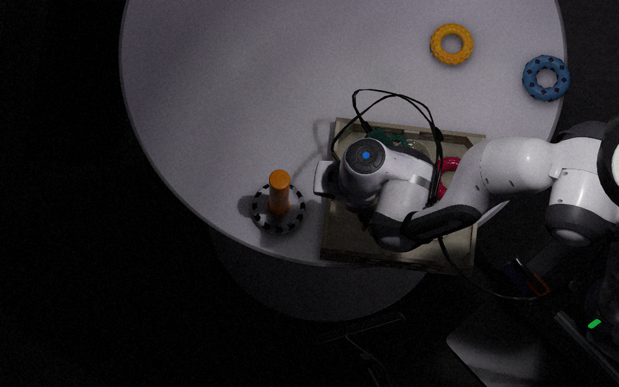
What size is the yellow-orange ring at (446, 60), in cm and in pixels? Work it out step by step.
Physical span ≈ 8.9 cm
Endpoints: (429, 44), (473, 44)
Span in pixels = 473 − 429 = 44 px
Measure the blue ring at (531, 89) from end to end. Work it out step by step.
Physical span ≈ 9.6 cm
Endpoints: (525, 88), (567, 67)
Span in pixels = √((567 − 525)² + (88 − 67)²) = 47 px
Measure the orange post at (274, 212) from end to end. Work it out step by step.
Physical span ≈ 10.5 cm
Endpoints: (262, 228), (294, 186)
Span in pixels = √((294 − 262)² + (228 − 186)²) = 53 px
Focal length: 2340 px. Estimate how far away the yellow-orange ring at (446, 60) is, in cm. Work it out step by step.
Distance = focal length × physical span / span in pixels = 2340 × 8.9 / 44 = 473.3 cm
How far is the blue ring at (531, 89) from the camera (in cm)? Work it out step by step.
Distance = focal length × physical span / span in pixels = 2340 × 9.6 / 47 = 478.0 cm
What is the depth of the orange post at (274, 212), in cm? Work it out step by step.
Distance = focal length × physical span / span in pixels = 2340 × 10.5 / 53 = 463.6 cm
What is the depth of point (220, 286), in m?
5.692
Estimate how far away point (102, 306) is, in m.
5.672
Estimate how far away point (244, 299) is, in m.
5.684
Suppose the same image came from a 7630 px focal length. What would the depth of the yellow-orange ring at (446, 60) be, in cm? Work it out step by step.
Distance = focal length × physical span / span in pixels = 7630 × 8.9 / 44 = 1543.3 cm
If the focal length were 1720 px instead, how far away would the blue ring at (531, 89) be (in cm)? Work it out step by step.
Distance = focal length × physical span / span in pixels = 1720 × 9.6 / 47 = 351.3 cm
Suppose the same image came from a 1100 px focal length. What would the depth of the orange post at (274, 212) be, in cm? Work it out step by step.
Distance = focal length × physical span / span in pixels = 1100 × 10.5 / 53 = 217.9 cm
